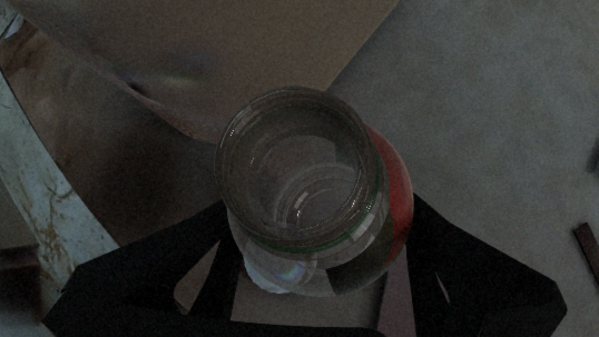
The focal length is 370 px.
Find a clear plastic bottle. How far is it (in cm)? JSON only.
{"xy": [293, 225], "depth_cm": 23.6}
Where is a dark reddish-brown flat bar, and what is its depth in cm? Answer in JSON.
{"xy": [592, 257], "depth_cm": 27.2}
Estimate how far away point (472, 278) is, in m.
0.068
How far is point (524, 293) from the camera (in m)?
0.061
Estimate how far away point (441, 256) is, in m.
0.085
